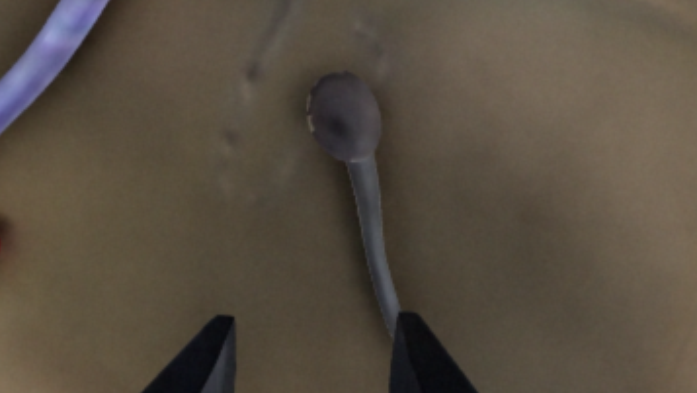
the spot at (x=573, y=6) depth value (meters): 0.12
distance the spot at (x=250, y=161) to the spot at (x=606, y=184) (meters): 0.07
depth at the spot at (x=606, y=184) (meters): 0.13
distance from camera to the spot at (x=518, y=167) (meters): 0.13
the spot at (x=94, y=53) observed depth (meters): 0.13
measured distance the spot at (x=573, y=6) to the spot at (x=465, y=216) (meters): 0.04
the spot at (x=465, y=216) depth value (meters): 0.14
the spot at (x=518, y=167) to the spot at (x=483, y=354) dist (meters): 0.04
